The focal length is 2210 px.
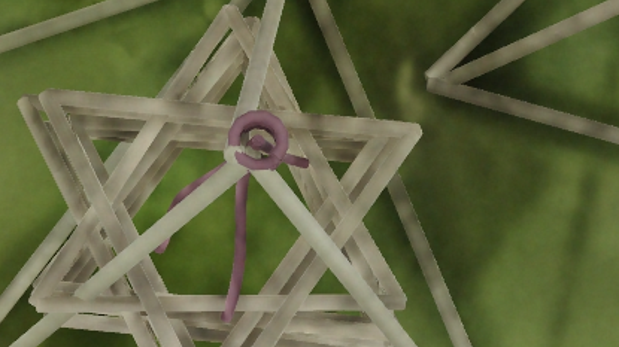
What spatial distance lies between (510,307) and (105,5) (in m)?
0.162

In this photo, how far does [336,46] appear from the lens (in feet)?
2.336

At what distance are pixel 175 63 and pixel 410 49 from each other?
0.077m

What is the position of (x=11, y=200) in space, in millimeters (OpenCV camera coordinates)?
(-95, 9, 705)

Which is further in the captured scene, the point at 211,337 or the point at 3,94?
the point at 3,94

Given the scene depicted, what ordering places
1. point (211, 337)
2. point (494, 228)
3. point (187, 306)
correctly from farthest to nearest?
point (494, 228) → point (211, 337) → point (187, 306)

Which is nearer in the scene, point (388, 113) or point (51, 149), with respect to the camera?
point (51, 149)

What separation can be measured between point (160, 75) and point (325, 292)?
0.290ft

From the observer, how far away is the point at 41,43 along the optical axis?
2.342ft

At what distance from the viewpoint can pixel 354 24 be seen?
28.30 inches

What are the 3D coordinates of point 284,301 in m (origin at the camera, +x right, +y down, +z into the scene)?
(-0.007, 0.036, 0.615)

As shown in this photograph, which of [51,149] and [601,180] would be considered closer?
[51,149]

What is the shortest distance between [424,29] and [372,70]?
0.022 m

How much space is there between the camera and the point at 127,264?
59.4 cm

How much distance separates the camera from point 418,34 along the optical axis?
71.9 centimetres

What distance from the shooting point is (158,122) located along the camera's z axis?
625 millimetres

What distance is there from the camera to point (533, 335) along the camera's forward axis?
705 millimetres

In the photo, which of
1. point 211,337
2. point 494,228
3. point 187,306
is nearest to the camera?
point 187,306

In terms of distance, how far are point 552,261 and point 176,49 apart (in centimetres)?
13.9

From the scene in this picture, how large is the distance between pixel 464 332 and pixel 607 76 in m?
0.097

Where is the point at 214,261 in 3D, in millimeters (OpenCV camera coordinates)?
(-30, 28, 704)

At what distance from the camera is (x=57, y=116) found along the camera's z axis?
0.620m

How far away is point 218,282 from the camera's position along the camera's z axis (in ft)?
2.308
